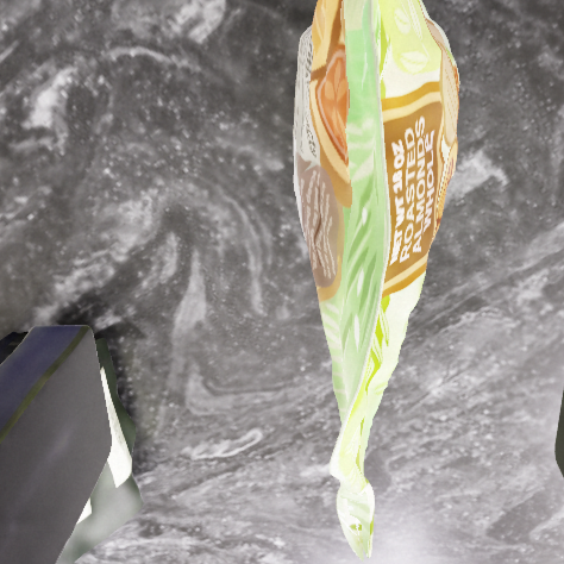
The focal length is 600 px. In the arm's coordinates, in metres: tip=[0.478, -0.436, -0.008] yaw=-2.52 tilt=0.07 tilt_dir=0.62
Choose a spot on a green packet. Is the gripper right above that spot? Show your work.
Green packet: at (370, 160)
Spot straight below the gripper: (349, 254)
Error right in the image ≈ 0.004 m
Error up in the image ≈ 0.023 m
Image right, in the arm's axes = (cos(yaw), sin(yaw)) = (cos(-2.52), sin(-2.52)) = (-0.813, -0.582)
Image up, in the arm's axes = (-sin(yaw), cos(yaw)) = (0.582, -0.813)
Move = error right × image right + error up × image up = 0.004 × (-0.813, -0.582) + 0.023 × (0.582, -0.813) = (0.010, -0.021) m
New position = tip + move = (0.478, -0.436) + (0.010, -0.021) = (0.488, -0.457) m
Length of the move = √(0.010² + (-0.021)²) = 0.023 m
Lined up (within 0.02 m)? 0.023 ≥ 0.02, so no
